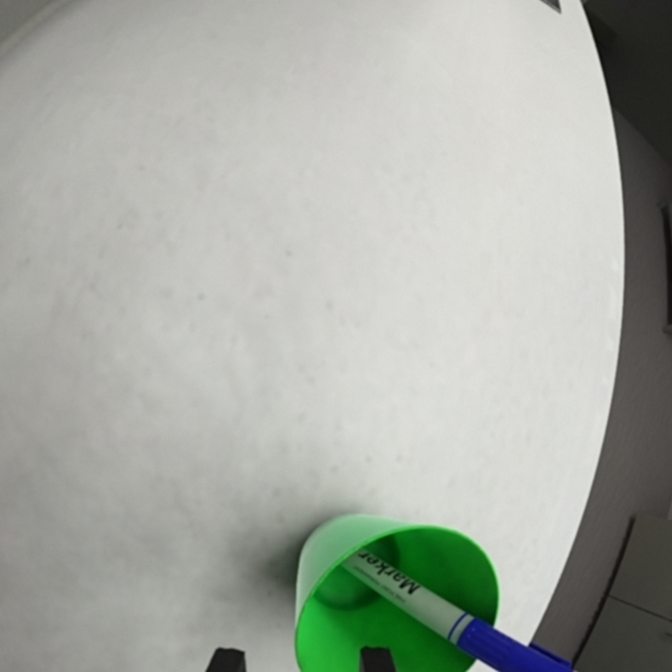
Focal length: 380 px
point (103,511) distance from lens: 0.15m
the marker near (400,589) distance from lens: 0.13m
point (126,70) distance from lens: 0.21m
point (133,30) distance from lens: 0.23m
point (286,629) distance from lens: 0.15m
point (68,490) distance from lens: 0.15m
